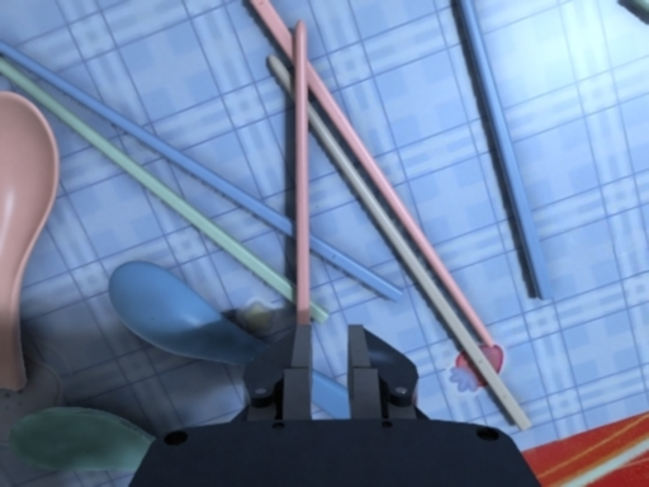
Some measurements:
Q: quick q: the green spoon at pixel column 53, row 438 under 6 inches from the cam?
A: no
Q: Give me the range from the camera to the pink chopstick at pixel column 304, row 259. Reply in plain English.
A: The z-distance from the camera to the pink chopstick at pixel column 304, row 259 is 9.3 inches.
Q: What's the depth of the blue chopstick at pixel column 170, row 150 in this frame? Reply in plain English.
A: Along the camera's viewing axis, the blue chopstick at pixel column 170, row 150 is 9.0 inches out.
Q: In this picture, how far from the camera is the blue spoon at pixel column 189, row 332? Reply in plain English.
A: The camera sees the blue spoon at pixel column 189, row 332 at a depth of 9.3 inches.
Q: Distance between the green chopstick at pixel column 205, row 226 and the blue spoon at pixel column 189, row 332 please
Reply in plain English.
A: The vector from the green chopstick at pixel column 205, row 226 to the blue spoon at pixel column 189, row 332 has a length of 2.0 inches.
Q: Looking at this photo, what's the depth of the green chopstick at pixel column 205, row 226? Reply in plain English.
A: The green chopstick at pixel column 205, row 226 is at a depth of 9.4 inches.
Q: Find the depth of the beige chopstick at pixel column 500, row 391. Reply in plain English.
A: The depth of the beige chopstick at pixel column 500, row 391 is 10.3 inches.
